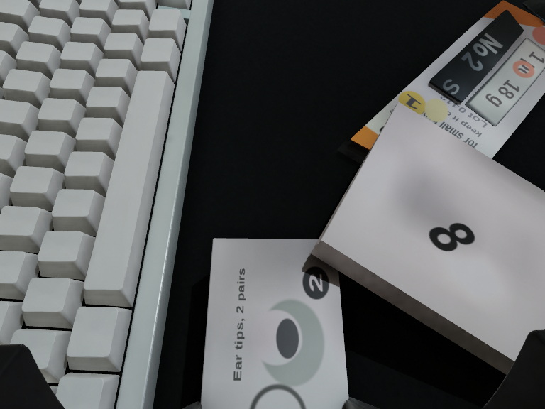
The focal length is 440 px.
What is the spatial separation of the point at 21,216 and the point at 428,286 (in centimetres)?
15.8

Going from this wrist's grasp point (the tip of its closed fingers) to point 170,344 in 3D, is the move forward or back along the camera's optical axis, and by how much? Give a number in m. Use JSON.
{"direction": "forward", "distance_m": 0.030}

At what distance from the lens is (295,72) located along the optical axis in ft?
0.843

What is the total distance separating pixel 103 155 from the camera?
189 millimetres

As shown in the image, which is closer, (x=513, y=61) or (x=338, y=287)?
(x=338, y=287)

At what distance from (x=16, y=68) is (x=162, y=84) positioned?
74 millimetres

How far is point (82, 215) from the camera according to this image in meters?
0.174

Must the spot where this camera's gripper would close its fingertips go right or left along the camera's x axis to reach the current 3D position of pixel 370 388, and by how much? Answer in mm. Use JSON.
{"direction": "right", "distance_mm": 39}

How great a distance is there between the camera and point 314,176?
0.221m

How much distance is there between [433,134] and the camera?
0.197 meters

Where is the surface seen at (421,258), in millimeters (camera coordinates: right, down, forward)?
(55, 20, 162)

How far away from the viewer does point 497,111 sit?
231 mm

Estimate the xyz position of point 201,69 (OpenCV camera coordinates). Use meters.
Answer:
(-0.040, -0.076, 0.245)

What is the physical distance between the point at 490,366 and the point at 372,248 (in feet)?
0.237

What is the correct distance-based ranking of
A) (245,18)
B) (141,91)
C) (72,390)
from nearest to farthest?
(72,390), (141,91), (245,18)

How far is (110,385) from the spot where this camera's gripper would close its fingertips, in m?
0.056

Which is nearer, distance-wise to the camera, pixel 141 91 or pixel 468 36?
pixel 141 91

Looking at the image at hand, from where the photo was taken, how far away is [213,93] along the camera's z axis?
249 mm

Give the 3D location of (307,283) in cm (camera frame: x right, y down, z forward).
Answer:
(1.3, 3.0, 16.4)

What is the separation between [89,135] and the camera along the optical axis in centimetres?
19.4

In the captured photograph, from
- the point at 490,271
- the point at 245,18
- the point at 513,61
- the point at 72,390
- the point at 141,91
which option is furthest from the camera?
the point at 245,18

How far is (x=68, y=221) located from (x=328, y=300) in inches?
4.24

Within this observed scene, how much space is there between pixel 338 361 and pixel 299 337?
15 mm

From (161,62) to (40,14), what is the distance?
0.073 meters

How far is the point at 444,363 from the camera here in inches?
6.91

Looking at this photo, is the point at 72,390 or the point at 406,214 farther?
the point at 406,214

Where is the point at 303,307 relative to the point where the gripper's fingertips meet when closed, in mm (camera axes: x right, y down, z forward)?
(12, -33, 10)
